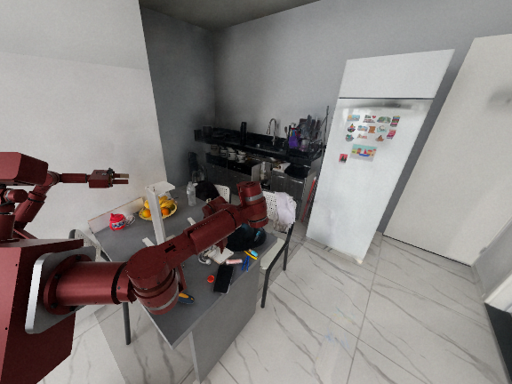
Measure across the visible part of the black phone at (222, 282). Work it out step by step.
Real size ≈ 16.1 cm
Opposite edges: (219, 294), (227, 265)
Size in the image = √((227 - 219)² + (294 - 265)²) = 30 px
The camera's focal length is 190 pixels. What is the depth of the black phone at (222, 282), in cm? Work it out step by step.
Depth = focal length · real size / size in the image = 190 · 16.1 / 30 = 102.0 cm
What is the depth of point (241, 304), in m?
1.25
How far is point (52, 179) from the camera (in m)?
0.76
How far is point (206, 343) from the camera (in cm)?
104.3
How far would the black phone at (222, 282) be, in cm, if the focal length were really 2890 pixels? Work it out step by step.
Depth = focal length · real size / size in the image = 2890 · 16.1 / 30 = 1551.0 cm
